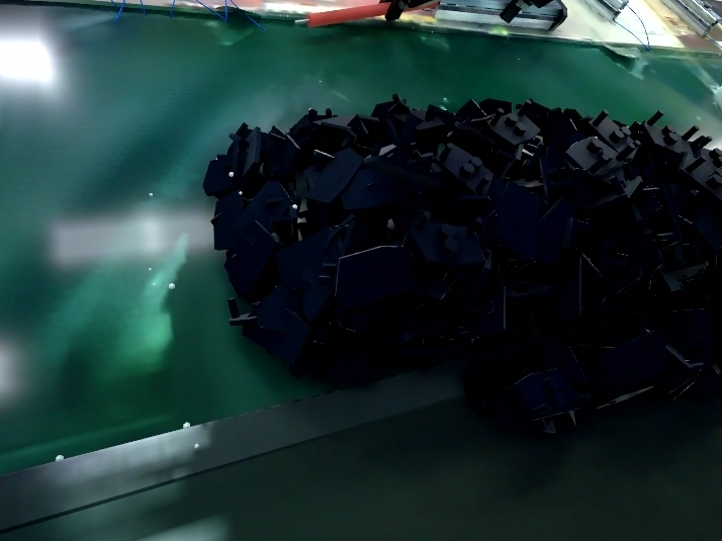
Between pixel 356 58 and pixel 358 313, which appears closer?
pixel 358 313

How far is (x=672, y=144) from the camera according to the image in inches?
16.40

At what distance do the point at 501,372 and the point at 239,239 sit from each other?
0.240 metres

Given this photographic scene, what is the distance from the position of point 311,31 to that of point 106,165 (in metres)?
0.326

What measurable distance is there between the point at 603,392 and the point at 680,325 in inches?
3.67

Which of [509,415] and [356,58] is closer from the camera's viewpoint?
[509,415]

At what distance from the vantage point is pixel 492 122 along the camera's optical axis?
0.388 meters

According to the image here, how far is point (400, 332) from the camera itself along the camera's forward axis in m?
0.327

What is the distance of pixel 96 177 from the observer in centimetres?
39.2

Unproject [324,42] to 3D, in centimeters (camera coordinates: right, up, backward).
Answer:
(-4.7, 29.4, -57.5)

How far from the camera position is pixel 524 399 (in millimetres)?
334

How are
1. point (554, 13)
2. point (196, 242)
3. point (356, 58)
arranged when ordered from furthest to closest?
point (554, 13) → point (356, 58) → point (196, 242)

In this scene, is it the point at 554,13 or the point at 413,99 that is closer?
the point at 413,99

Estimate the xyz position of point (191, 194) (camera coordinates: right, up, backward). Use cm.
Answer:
(-15.4, 6.9, -40.8)

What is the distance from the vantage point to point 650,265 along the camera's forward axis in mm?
359

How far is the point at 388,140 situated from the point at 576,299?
0.227 m

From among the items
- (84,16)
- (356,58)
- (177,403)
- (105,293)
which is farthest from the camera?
(356,58)

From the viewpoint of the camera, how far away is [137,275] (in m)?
0.357

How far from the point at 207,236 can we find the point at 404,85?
0.338 meters

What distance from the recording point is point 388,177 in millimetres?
332

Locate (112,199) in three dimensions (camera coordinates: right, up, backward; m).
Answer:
(-0.212, 0.061, -0.385)

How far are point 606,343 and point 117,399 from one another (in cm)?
38.7

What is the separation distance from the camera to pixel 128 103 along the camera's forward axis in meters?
0.442
